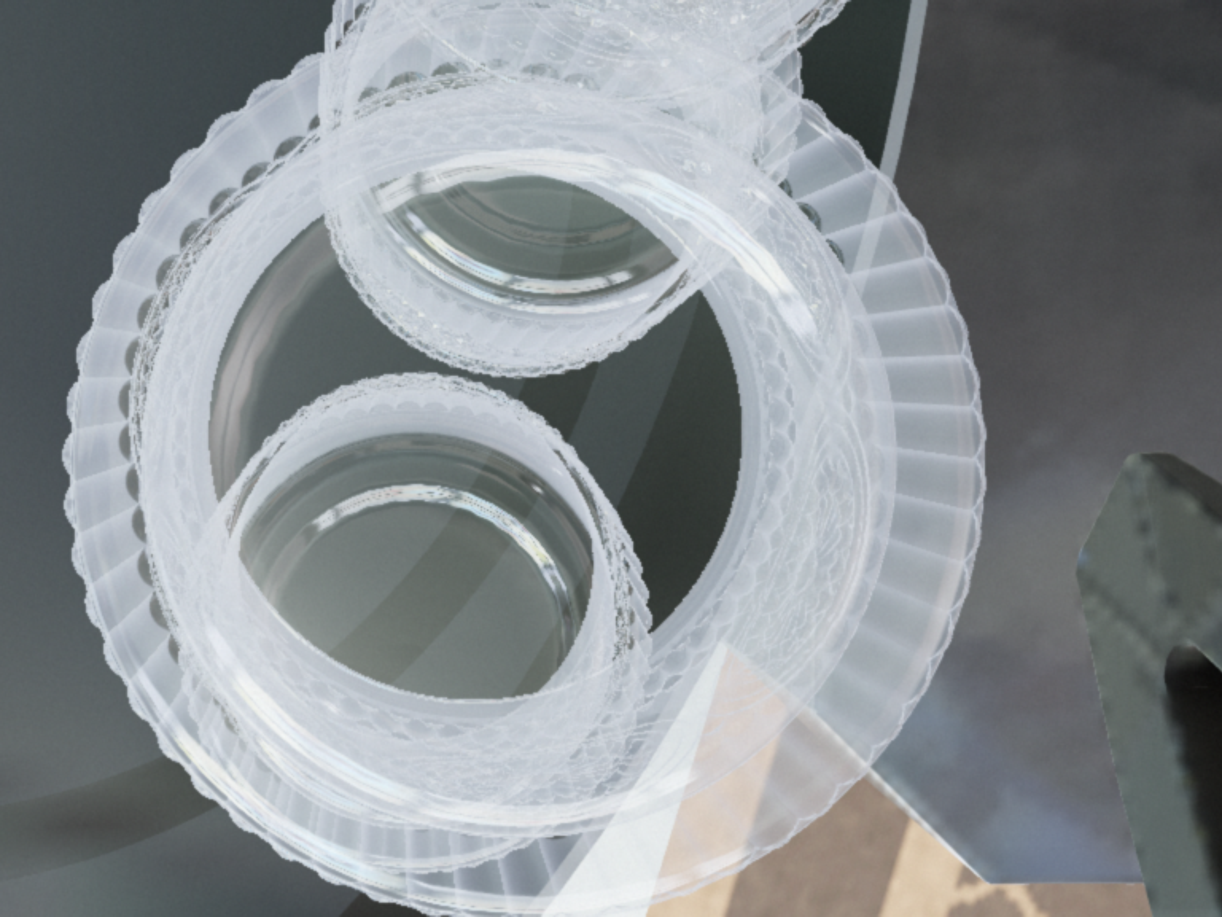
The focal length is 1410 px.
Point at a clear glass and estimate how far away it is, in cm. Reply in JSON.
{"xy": [562, 398], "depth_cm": 10.1}
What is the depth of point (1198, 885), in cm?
10.1
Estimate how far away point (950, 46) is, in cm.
48.1
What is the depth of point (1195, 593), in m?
0.100
